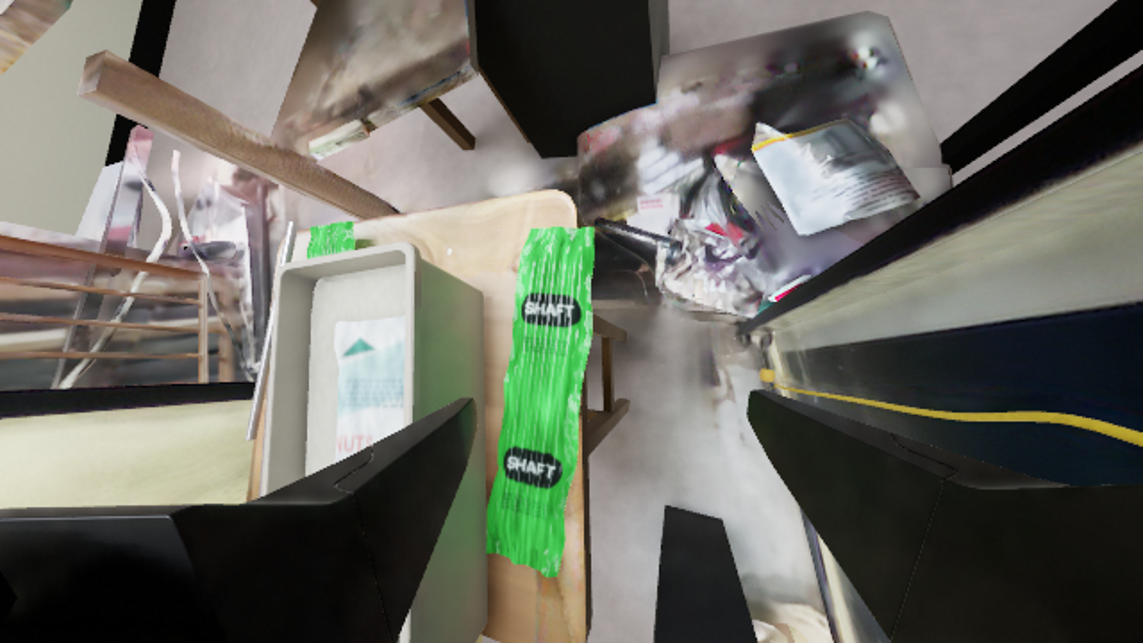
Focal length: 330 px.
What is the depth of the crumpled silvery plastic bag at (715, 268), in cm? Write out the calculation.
Real size ≈ 16.9 cm
Opposite edges: (704, 305), (726, 234)
Size in the image = √((726 − 704)² + (305 − 234)²) = 74 px
Distance = focal length × real size ÷ size in the image = 330 × 16.9 ÷ 74 = 75.4 cm
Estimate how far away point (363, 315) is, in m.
0.219
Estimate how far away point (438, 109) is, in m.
1.006
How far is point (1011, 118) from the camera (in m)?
0.468
